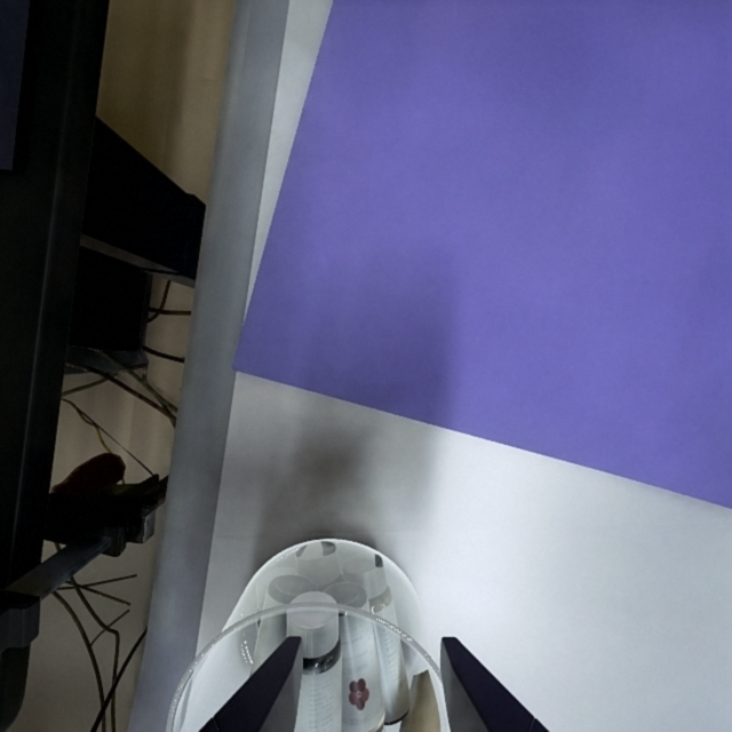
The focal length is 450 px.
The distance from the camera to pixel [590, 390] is 0.24 metres.
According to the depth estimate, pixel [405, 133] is 0.23 metres from the camera.
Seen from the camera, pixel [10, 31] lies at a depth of 0.19 metres.
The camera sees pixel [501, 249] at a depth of 0.24 metres.
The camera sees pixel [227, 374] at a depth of 0.24 metres.
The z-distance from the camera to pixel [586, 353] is 0.24 metres.
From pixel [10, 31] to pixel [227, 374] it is 0.17 metres.
